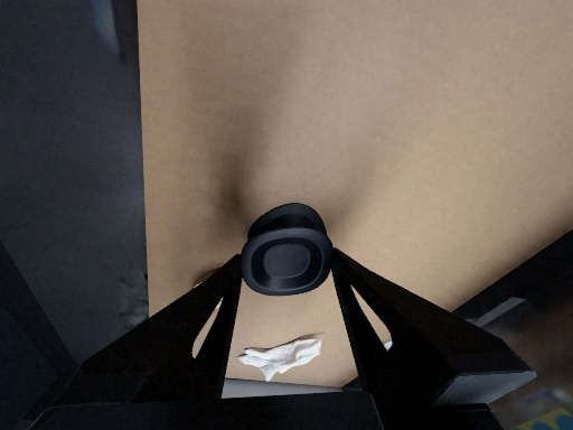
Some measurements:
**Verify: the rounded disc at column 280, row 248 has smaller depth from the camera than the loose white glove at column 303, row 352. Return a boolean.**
True

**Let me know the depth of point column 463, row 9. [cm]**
7.4

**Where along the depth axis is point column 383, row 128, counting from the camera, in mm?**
96

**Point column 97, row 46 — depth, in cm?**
7.8

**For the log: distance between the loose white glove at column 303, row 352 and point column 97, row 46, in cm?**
30.6

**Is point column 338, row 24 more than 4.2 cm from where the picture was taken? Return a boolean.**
True

